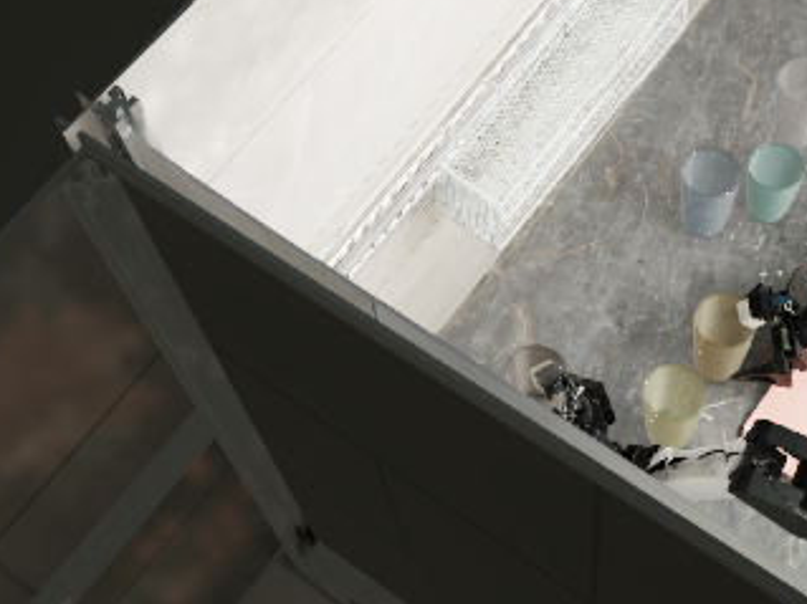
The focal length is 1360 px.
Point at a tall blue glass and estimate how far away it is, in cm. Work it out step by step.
Position in the image: (707, 168)
Edges: (710, 146), (710, 236)
Apparent size = 236 - 146 = 90 px
Real size ≈ 14.0 cm
Depth = focal length * real size / apparent size = 1360 * 14.0 / 90 = 211.6 cm
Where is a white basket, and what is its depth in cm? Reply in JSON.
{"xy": [441, 193], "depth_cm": 175.1}
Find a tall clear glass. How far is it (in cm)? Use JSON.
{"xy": [800, 114], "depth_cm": 201.6}
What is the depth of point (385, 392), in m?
1.12
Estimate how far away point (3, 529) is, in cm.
133.8
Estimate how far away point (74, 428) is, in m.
1.35
